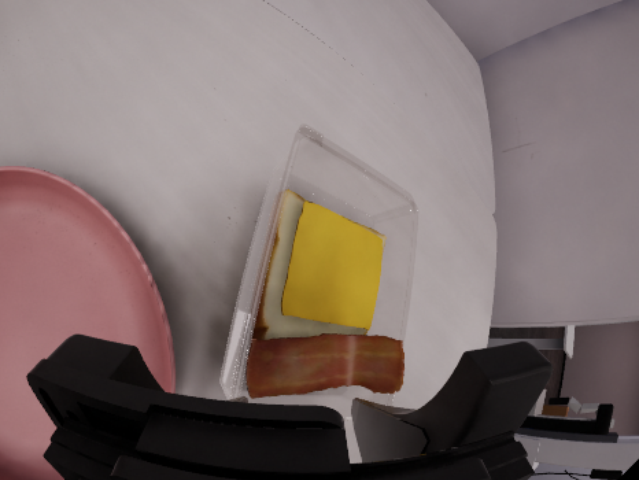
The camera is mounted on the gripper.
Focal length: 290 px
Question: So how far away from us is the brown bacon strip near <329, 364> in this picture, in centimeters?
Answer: 20.8

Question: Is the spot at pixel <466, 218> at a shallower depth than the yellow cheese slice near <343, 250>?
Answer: no

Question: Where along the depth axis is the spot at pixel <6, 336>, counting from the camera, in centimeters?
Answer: 9.6

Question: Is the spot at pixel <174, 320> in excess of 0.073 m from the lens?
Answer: yes

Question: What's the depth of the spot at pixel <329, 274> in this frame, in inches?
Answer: 8.5

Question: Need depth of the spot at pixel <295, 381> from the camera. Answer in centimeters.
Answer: 18.8

